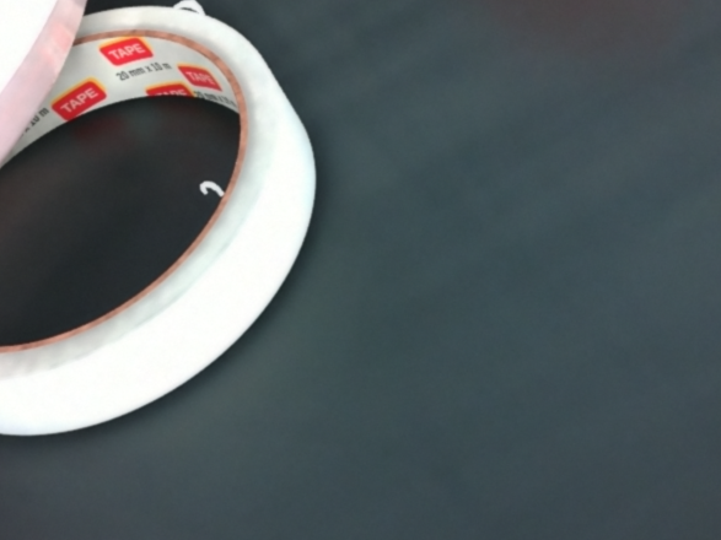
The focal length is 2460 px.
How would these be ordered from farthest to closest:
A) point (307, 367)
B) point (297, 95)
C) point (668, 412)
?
point (297, 95)
point (307, 367)
point (668, 412)

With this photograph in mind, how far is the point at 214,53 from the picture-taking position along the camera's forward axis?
18.78 inches

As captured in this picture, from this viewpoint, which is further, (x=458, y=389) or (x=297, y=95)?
(x=297, y=95)

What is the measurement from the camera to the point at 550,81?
18.26 inches

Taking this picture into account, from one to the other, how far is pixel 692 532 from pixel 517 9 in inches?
5.17

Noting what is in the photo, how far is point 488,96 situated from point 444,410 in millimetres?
73

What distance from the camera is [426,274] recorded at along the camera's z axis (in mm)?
445

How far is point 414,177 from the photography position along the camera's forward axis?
0.462m

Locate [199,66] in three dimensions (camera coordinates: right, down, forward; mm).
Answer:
(-32, -40, 486)

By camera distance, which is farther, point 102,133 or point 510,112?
point 102,133

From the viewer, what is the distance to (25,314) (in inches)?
18.87

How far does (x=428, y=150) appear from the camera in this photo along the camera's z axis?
0.465 m

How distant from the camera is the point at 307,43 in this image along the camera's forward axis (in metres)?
0.497

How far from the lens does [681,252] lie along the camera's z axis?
1.397ft

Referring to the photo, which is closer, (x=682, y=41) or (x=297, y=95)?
(x=682, y=41)

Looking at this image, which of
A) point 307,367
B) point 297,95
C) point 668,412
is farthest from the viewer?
point 297,95

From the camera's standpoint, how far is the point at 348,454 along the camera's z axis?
16.77 inches

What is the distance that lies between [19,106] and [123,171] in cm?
3.3

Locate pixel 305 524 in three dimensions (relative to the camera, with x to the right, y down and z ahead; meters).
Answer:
(-0.009, 0.044, 0.420)

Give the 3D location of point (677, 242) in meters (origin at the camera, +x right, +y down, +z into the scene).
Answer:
(0.055, -0.005, 0.427)

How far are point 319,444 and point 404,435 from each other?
0.63 inches

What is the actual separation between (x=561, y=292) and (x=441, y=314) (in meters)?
0.022

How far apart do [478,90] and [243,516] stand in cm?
9.8
